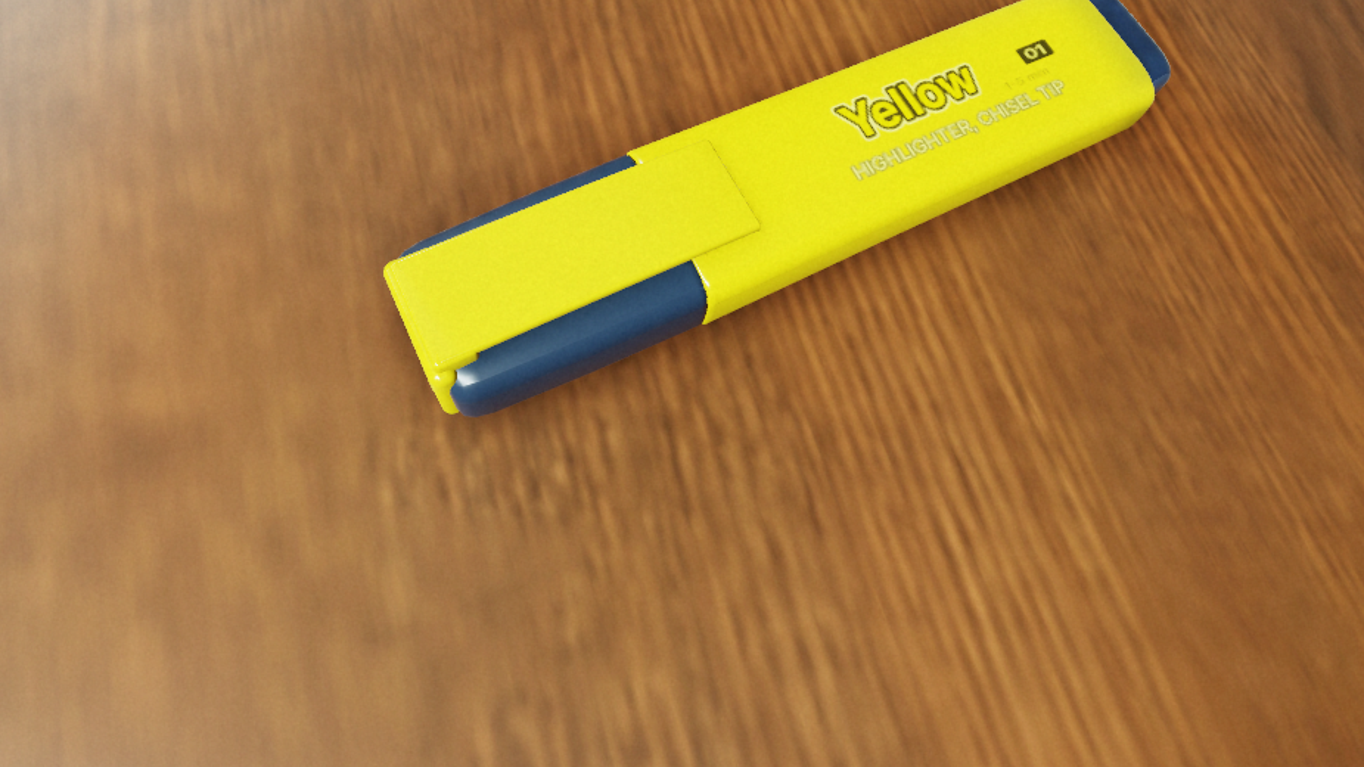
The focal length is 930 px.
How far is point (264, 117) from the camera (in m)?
0.133
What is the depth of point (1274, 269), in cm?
13.9
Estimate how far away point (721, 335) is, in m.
0.125
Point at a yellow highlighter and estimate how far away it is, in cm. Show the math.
Location: (853, 196)
Endpoints: (875, 57), (943, 212)
Apparent size = sqrt((943 - 875)^2 + (212 - 57)^2) = 169 px
Physical size: about 2.4 cm
Depth = focal length * physical size / apparent size = 930 * 2.4 / 169 = 13.2 cm
